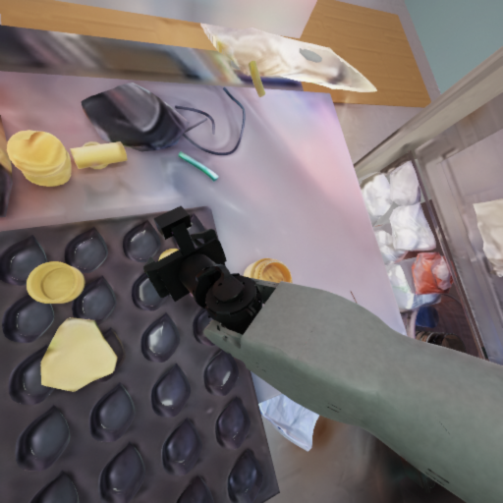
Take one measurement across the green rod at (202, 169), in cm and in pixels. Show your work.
True size ≈ 10.8 cm
Opposite edges: (179, 152), (216, 179)
Size in the image = √((216 - 179)² + (179 - 152)²) = 46 px
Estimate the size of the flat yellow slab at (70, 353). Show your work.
True size ≈ 10.6 cm
Opposite edges: (58, 328), (86, 384)
Size in the image = √((86 - 58)² + (384 - 328)²) = 63 px
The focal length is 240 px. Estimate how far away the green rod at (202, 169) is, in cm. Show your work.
Depth = focal length · true size / size in the image = 240 · 10.8 / 46 = 56.3 cm
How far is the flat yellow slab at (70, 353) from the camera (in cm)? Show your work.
Depth = focal length · true size / size in the image = 240 · 10.6 / 63 = 40.4 cm
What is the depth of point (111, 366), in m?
0.42
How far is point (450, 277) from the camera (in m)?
1.15
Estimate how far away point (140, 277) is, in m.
0.48
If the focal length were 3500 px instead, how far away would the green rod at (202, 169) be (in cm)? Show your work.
Depth = focal length · true size / size in the image = 3500 · 10.8 / 46 = 821.7 cm
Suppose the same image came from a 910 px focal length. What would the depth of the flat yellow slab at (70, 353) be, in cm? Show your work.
Depth = focal length · true size / size in the image = 910 · 10.6 / 63 = 153.1 cm
